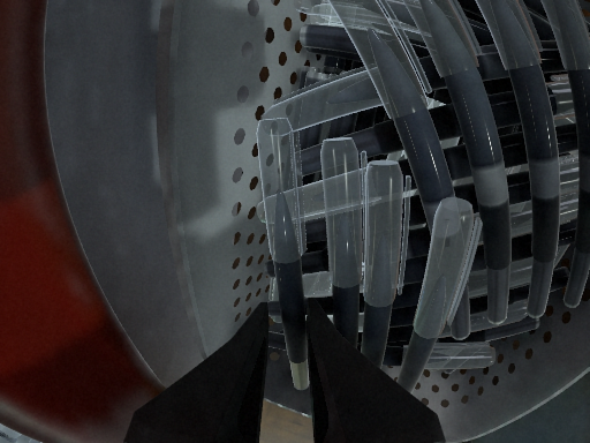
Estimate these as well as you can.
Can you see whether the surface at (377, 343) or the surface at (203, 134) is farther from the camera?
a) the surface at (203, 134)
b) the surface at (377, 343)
b) the surface at (377, 343)
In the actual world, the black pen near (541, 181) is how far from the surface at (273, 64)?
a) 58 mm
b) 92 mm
b) 92 mm
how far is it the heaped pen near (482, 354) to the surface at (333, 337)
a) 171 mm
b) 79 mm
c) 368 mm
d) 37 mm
b) 79 mm
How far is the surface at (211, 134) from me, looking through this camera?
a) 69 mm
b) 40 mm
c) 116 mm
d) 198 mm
a) 69 mm
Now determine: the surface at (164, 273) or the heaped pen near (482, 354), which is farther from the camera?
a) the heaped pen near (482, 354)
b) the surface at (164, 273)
b) the surface at (164, 273)
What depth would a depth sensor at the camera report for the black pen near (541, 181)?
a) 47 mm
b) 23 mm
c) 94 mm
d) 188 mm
a) 47 mm
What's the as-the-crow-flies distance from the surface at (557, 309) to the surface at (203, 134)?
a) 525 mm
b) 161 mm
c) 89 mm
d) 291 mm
b) 161 mm
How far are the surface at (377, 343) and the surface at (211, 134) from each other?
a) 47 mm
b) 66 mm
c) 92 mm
c) 92 mm
